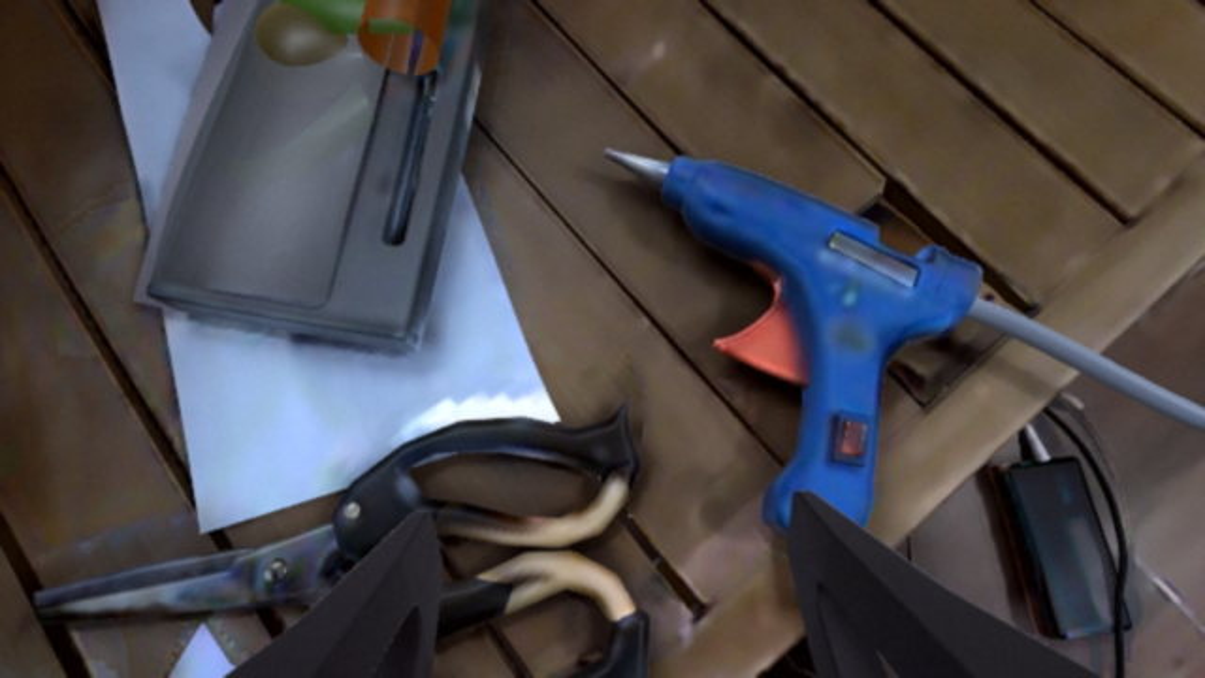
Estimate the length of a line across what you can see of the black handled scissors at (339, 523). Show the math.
True span ≈ 18.7 cm
Opposite edges: (34, 596), (638, 453)
Span in the image = √((638 − 34)² + (596 − 453)²) = 621 px
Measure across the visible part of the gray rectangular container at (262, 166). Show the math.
True span ≈ 10.3 cm
Opposite edges: (184, 122), (457, 182)
Span in the image = √((457 − 184)² + (182 − 122)²) = 280 px
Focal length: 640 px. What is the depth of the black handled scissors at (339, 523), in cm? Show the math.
Distance from the camera = focal length × true span ÷ span in the image = 640 × 18.7 ÷ 621 = 19.3 cm
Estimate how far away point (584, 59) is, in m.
0.25
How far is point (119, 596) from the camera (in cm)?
19.0
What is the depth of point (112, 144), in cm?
23.9
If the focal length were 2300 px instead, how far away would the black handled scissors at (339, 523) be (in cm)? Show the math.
Distance from the camera = focal length × true span ÷ span in the image = 2300 × 18.7 ÷ 621 = 69.3 cm
